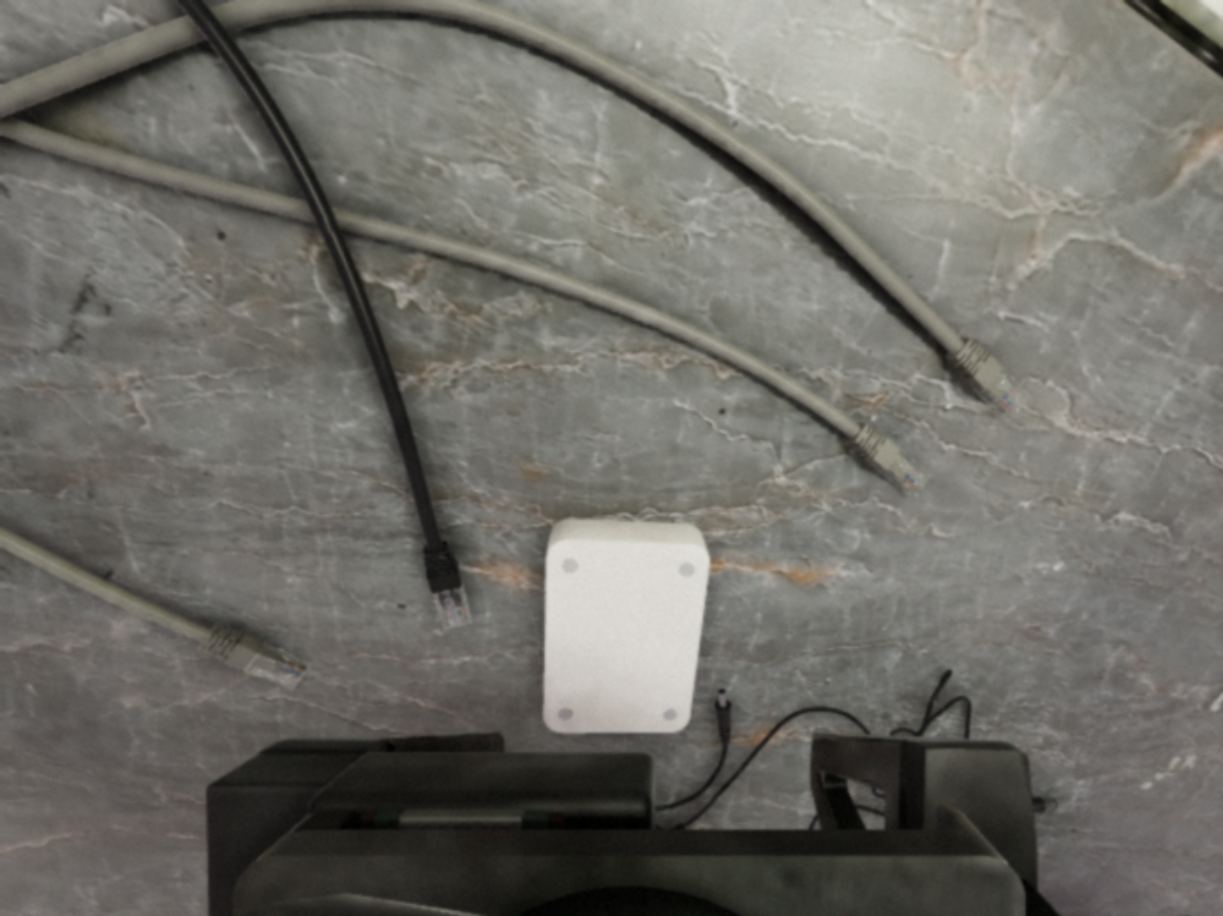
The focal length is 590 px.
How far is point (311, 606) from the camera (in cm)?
26.6
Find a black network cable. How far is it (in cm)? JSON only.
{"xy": [452, 603], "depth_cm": 25.8}
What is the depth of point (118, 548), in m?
0.248
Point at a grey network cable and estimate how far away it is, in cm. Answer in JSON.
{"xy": [245, 13], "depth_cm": 18.2}
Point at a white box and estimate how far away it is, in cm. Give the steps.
Pixel: (610, 650)
Endpoints: (544, 624), (701, 630)
Apparent span = √((701 − 544)² + (630 − 624)²) = 157 px
Physical span ≈ 6.9 cm
Depth = focal length × physical span / apparent span = 590 × 6.9 / 157 = 25.9 cm
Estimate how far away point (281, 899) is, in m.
0.076
